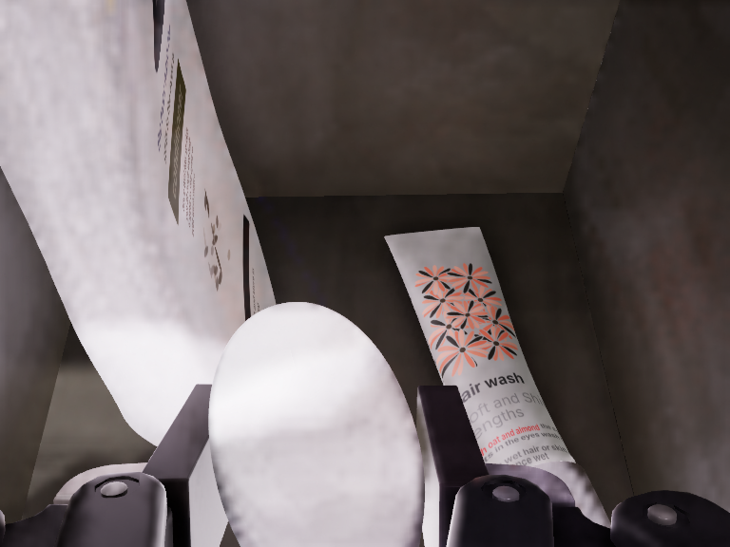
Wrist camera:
Checking: how far is the white container at (321,478) from my camera right now? Tell me briefly.
Answer: Depth: 108 mm.
Checking: how far is point (505,344) from my camera right now? Tell me briefly.
Answer: Depth: 243 mm.
Checking: how far is point (281,159) from my camera right now? Tell me briefly.
Answer: Depth: 292 mm.
Checking: how far is point (563,35) from my camera right now? Tell me briefly.
Answer: Depth: 251 mm.
Checking: how far is point (564,5) from my camera right now? Tell me briefly.
Answer: Depth: 242 mm.
Checking: how far is point (376,292) from my camera right now? Tell me briefly.
Answer: Depth: 280 mm.
What depth does the camera see point (302,46) at? Tell me briefly.
Answer: That's 252 mm.
Estimate the camera's range to point (259,124). Tell me briefly.
Answer: It's 279 mm away.
